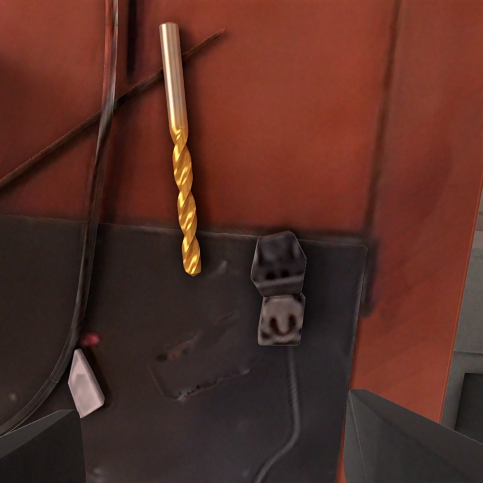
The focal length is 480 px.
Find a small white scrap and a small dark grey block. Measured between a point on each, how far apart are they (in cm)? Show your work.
Small white scrap: pixel (90, 390), depth ≈ 20.1 cm
Small dark grey block: pixel (286, 269), depth ≈ 18.3 cm
Difference across the image ≈ 9.5 cm
Depth difference = 20.1 − 18.3 = 1.8 cm
Distance = √(difference across the image² + depth difference²) = √(9.5² + 1.8²) = 9.7 cm
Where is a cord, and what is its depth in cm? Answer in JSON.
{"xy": [100, 154], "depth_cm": 18.2}
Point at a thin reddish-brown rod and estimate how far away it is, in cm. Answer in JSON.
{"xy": [71, 136], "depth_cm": 18.5}
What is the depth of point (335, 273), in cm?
19.6
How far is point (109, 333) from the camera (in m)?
0.20
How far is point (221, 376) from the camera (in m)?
0.20
